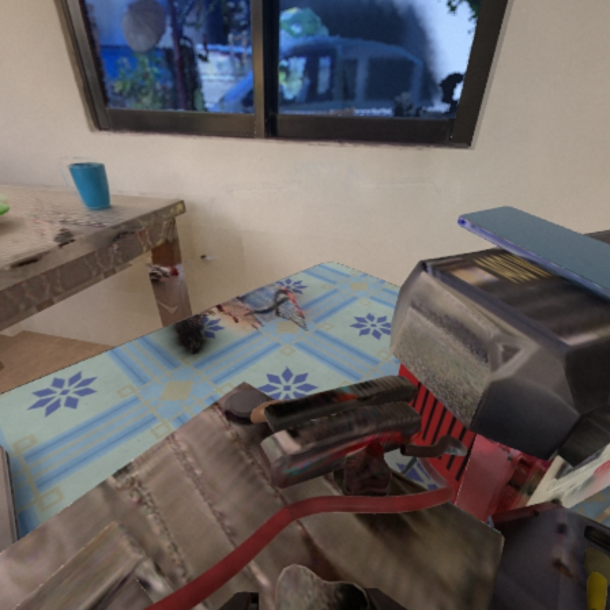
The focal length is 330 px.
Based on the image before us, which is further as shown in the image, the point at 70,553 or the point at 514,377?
the point at 514,377

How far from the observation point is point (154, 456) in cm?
14.0

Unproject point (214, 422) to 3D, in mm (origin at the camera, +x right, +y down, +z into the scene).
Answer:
(-44, 58, 158)

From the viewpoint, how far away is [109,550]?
0.325ft

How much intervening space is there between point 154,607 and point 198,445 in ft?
0.252

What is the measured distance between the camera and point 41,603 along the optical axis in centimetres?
8.7

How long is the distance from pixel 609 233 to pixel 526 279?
0.579 feet

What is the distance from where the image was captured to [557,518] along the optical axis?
16.8 cm

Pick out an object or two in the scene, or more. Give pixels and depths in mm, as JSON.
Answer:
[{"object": "black clamp", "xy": [334, 424], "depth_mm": 126}, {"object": "black housing", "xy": [519, 330], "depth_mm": 208}, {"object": "blue cup", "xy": [95, 177], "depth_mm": 950}, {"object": "smartphone", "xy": [603, 268], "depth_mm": 267}]

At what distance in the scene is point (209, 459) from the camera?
0.140 metres

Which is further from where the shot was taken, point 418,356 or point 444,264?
point 444,264

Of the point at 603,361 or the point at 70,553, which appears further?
the point at 603,361

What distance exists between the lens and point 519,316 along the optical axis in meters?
0.221

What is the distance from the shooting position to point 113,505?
12.1 cm

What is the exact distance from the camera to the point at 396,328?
29.2 centimetres

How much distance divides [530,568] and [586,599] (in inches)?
0.81

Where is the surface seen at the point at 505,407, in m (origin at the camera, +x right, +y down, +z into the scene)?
(0.124, 0.065, 0.205)

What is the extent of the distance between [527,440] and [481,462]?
6.9 cm
